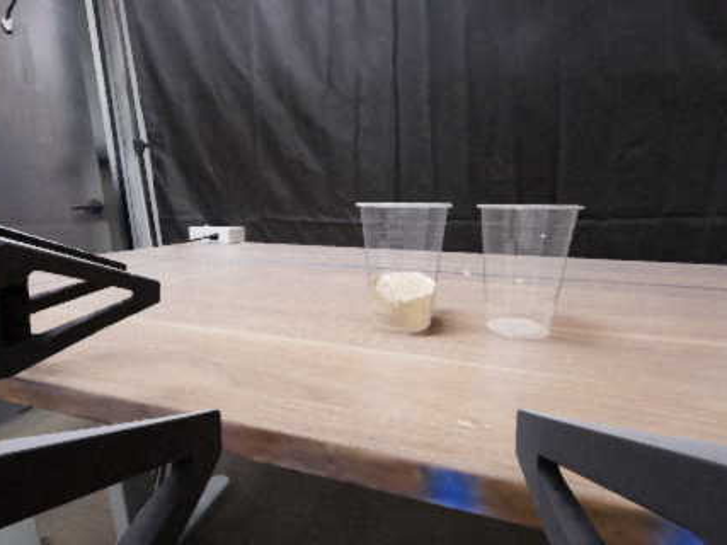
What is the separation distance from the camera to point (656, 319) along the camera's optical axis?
354 millimetres

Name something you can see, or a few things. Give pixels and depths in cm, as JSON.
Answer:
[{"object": "white box", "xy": [213, 237], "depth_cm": 100.0}, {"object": "clear plastic cup", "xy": [516, 256], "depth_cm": 28.8}]

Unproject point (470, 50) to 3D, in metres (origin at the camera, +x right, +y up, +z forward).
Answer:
(0.258, 0.526, 0.778)

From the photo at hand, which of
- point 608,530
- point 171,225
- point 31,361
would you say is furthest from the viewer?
point 171,225

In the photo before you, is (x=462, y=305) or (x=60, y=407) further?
(x=462, y=305)

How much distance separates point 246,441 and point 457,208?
761 mm

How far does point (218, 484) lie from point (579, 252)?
4.453ft

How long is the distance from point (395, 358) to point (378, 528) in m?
1.063

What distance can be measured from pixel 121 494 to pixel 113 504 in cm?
5.1

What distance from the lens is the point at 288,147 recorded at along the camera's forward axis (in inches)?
37.50

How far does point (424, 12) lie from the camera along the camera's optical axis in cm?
79.0

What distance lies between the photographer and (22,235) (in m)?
0.256

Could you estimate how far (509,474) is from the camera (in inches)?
6.13

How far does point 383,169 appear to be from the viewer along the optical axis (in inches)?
34.83

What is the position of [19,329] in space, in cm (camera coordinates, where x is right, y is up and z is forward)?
(-16.9, -2.8, 18.2)

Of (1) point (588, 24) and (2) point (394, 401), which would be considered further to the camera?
(1) point (588, 24)

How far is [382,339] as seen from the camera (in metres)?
0.316

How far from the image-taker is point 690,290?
0.471 meters
